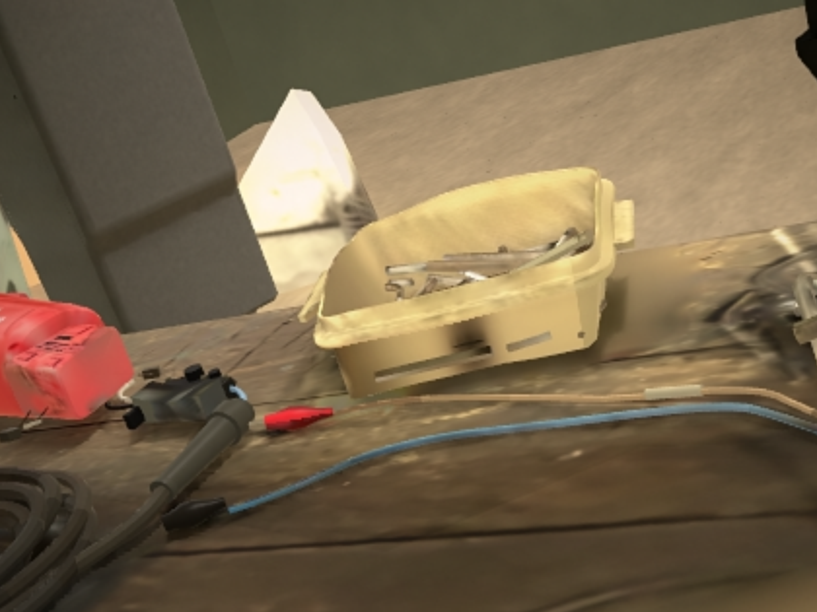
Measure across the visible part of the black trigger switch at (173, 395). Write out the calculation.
Real span ≈ 5.7 cm
Edges: (130, 400), (229, 389)
Span in pixels = √((229 - 130)² + (400 - 389)²) = 100 px
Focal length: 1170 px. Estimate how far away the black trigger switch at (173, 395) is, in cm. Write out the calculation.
Distance = focal length · real span / span in pixels = 1170 · 5.7 / 100 = 66.7 cm
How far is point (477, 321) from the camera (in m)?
0.587
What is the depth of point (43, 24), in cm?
92.9
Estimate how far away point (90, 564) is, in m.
0.536
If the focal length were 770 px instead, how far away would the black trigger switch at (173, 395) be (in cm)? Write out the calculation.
Distance = focal length · real span / span in pixels = 770 · 5.7 / 100 = 43.9 cm
